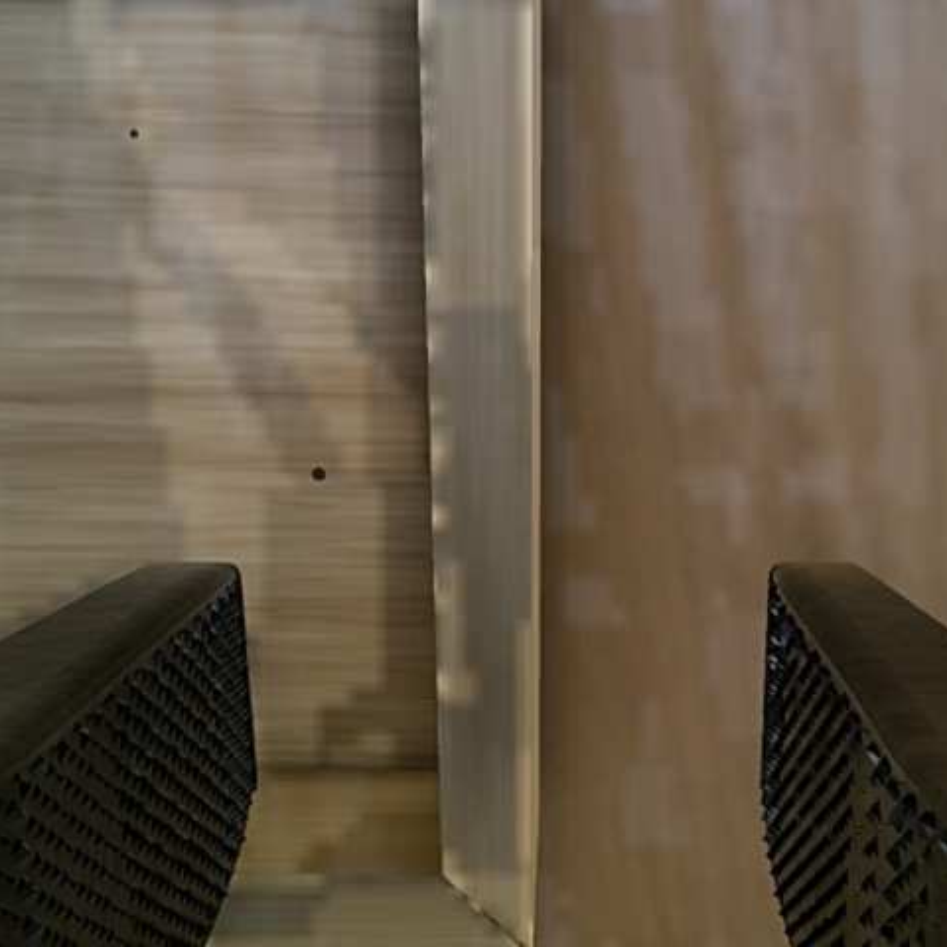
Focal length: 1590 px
<question>hand lined up w/ pixel column 85, row 271 to within 0.8 inches? Yes or no?</question>
<answer>No</answer>
<question>find the forward offset of pixel column 85, row 271 from the fingertips along the approach axis
Reply in plain English.</question>
<answer>The fingertips would draw even with pixel column 85, row 271 after a forward move of 1.1 inches.</answer>
<question>Q: in the gripper's frame, how should the end effector translate to align with pixel column 281, row 517? Reply in plain English.</question>
<answer>The gripper is lined up with pixel column 281, row 517 once it moves 0.9 inches left and 0.1 inches up.</answer>
<question>How far do I need to slide sideways to line up with pixel column 792, row 227? Reply in plain English.</question>
<answer>Lining my fingers up with pixel column 792, row 227 takes a sideways move of 1.0 inches right.</answer>
<question>How much reach is still needed along the approach axis to get level with pixel column 281, row 517? Reply in plain English.</question>
<answer>In the pointing direction, the distance still to close between the jaws and pixel column 281, row 517 is 1.1 inches.</answer>
